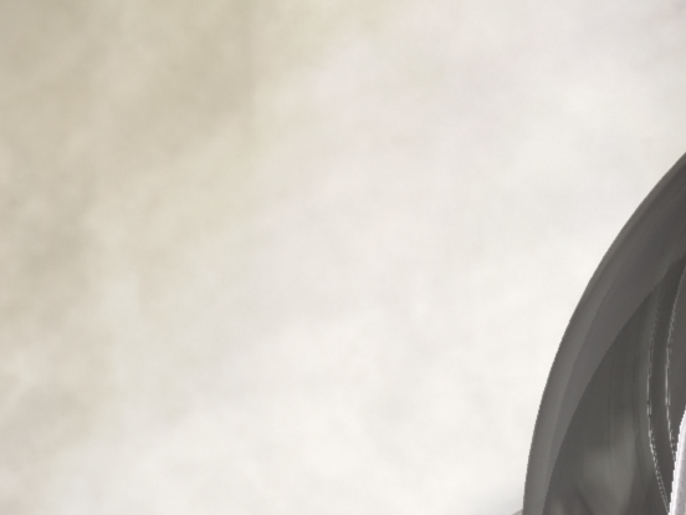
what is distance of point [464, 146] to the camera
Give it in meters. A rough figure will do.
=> 0.34 meters
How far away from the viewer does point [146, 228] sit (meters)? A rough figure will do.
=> 0.38 meters
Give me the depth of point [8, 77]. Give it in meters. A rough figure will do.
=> 0.39 meters
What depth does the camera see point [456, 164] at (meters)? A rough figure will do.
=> 0.34 meters
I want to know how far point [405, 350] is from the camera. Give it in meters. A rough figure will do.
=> 0.36 meters
